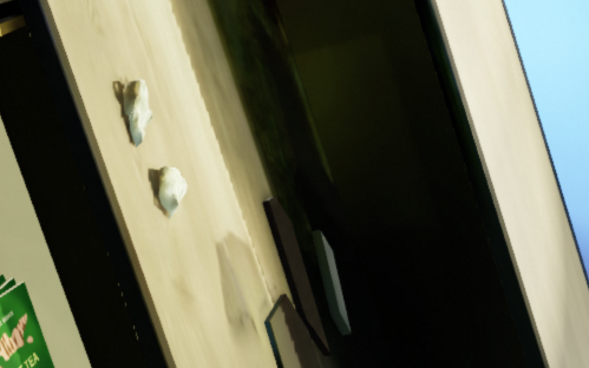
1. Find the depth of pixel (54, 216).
2.05 metres
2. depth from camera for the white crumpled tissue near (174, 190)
1.96 metres
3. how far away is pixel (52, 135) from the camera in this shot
2.02 metres
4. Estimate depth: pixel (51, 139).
2.02 metres
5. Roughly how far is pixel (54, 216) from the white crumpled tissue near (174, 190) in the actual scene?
0.17 metres
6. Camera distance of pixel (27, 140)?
2.03 metres
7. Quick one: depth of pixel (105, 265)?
2.05 metres
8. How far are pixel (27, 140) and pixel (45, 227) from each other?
0.11 metres
